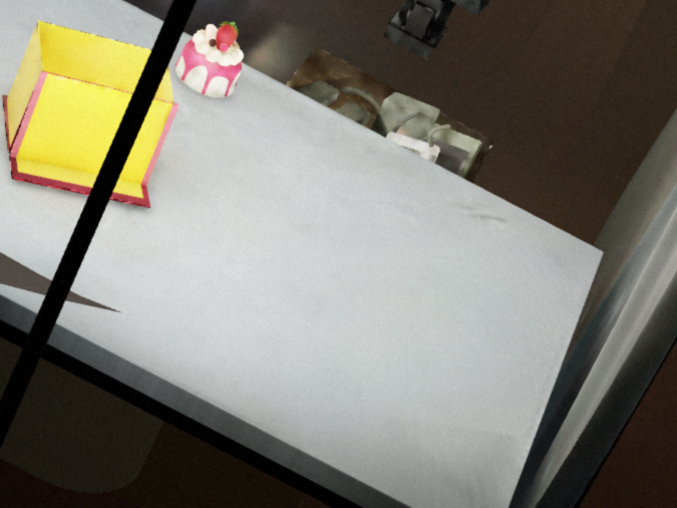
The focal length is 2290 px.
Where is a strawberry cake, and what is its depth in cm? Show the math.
Pixel: (223, 56)
Edge pixels: (198, 92), (228, 22)
Apparent span = √((228 - 198)² + (92 - 22)²) = 76 px
True span ≈ 8.3 cm
Depth = focal length · true span / apparent span = 2290 · 8.3 / 76 = 250.1 cm
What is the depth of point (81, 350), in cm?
203.2
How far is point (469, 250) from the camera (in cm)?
245.0
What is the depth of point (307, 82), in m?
3.021
